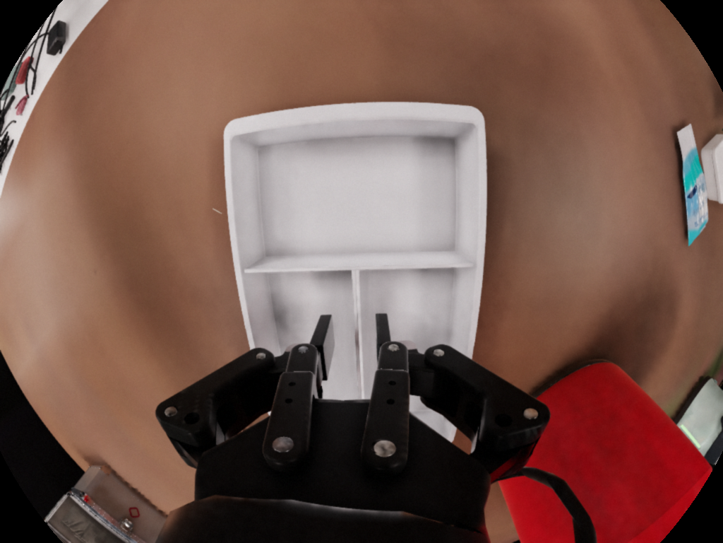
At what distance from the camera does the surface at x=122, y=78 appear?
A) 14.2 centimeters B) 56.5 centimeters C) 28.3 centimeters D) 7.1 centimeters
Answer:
A
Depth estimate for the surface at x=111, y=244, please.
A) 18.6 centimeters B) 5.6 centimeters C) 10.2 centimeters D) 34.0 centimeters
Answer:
A
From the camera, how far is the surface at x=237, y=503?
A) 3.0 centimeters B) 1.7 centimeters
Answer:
A
